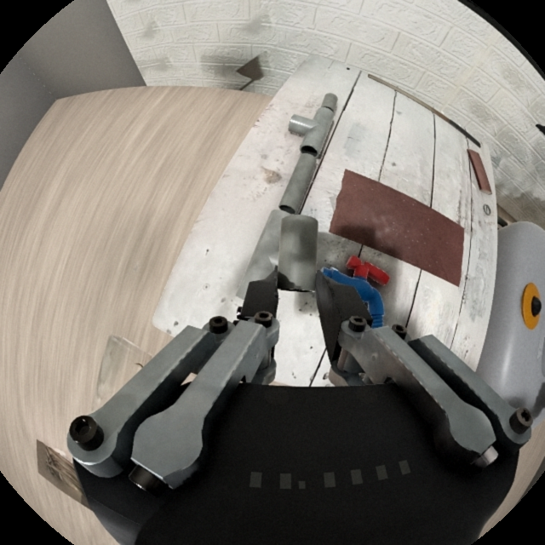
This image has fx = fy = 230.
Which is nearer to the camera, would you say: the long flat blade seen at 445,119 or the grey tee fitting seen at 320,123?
The grey tee fitting.

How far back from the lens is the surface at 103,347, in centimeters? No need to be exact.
48cm.

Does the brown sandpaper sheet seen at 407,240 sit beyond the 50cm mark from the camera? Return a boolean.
False

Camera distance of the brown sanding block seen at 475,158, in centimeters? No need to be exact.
28cm.

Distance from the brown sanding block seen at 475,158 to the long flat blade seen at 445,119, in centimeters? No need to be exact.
10cm.

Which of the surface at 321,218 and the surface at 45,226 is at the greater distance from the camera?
The surface at 45,226.

